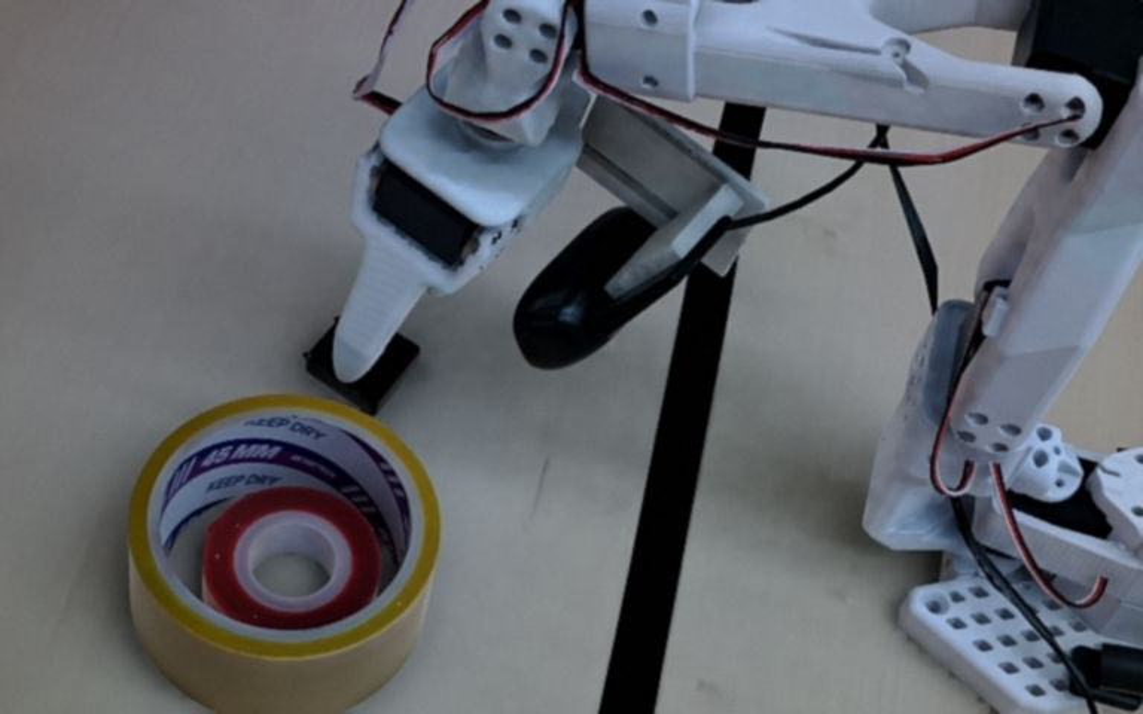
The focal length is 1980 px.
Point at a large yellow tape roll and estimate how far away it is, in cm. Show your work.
Location: (223, 455)
Endpoints: (129, 554), (437, 554)
Size in the image = 437 − 129 = 308 px
Actual size ≈ 9.2 cm
Distance from the camera = focal length × actual size ÷ size in the image = 1980 × 9.2 ÷ 308 = 59.1 cm
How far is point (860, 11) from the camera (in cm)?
50.2
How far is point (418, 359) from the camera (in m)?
0.699
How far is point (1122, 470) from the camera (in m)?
0.632
